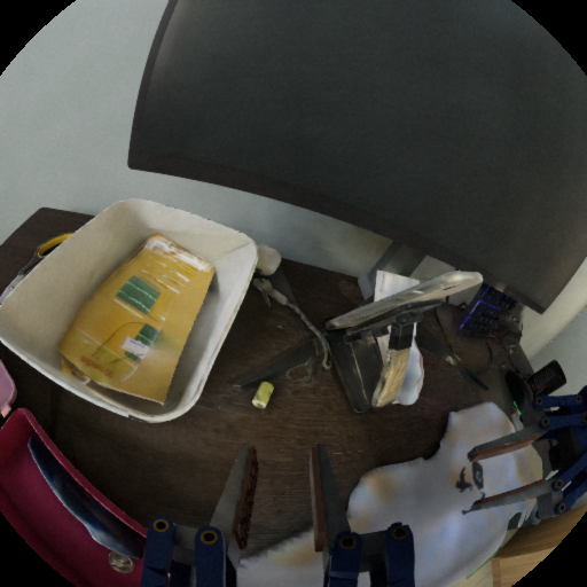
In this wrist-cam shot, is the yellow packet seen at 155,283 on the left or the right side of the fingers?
My answer: left.
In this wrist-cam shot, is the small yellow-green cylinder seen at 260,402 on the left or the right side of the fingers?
My answer: left.
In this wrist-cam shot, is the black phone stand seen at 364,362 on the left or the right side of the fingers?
My answer: right.
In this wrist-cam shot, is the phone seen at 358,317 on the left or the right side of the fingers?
My answer: right.
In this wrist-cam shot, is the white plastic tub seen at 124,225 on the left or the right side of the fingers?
My answer: left.
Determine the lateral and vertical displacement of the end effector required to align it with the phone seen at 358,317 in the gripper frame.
Go 6.5 cm to the right and 5.1 cm up.
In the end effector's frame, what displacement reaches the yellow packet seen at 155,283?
The hand-frame displacement from the fingertips to the yellow packet seen at 155,283 is 13.2 cm to the left, 8.2 cm up and 12.3 cm forward.
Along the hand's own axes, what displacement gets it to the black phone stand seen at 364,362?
The fingertips will meet the black phone stand seen at 364,362 after a gripper-frame move of 8.5 cm to the right, 1.1 cm down and 15.6 cm forward.
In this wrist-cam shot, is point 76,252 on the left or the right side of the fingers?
My answer: left.
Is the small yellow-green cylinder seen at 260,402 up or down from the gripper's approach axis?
You'd move down.
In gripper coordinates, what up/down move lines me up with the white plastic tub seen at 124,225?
For the arm to point straight at the white plastic tub seen at 124,225, its up/down shift in the gripper's frame is 14.4 cm up.
